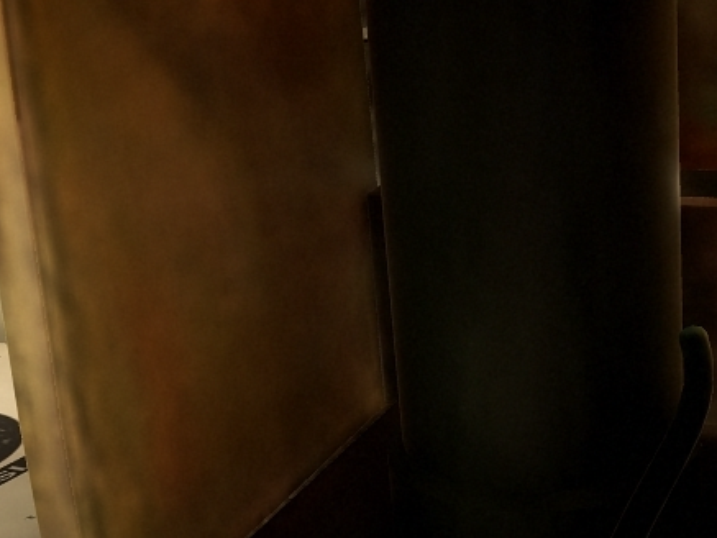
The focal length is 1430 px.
**How far back from the lens is the dark utensil at (627,527), in metres? Tell me briefly.**
I'd say 0.192 meters.

**What distance separates pixel (202,533) from the camera, in metres? Tell me briefly.**
Roughly 0.271 meters.

**Distance of pixel (87,110) relative to the dark utensil at (627,527), in metres? Tell me briefly.**
Approximately 0.110 meters.

**Tell me which of pixel (232,371) and pixel (87,110) sits nearer to the lens. Tell me briefly.**
Pretty sure it's pixel (87,110).

**how far away is pixel (479,109) from the camera in this shot
Report lengths in metres. Tell me briefly.**
0.229 meters from the camera.

**Estimate how far from the lens pixel (122,504) is. Report lengths in metres. Tell me briefly.**
About 0.248 meters from the camera.

**Need to know the nearer one: pixel (365,506) or pixel (91,410). Tell me briefly.**
Pixel (91,410) is closer.

